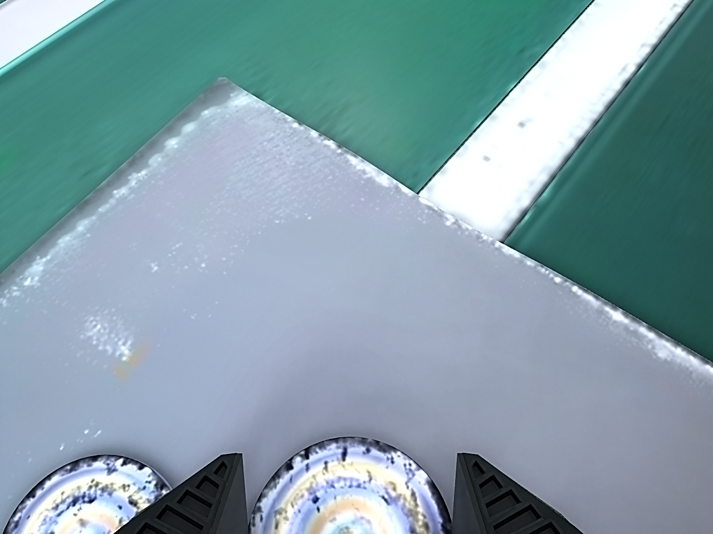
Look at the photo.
Is point [226, 487] less than 6 centimetres from the camera? Yes or no?
No.

Which one's further back, point [701, 113] or point [416, 306]?
point [701, 113]

What is the depth value of point [298, 65], in cm? Leave out the unit.
24.1

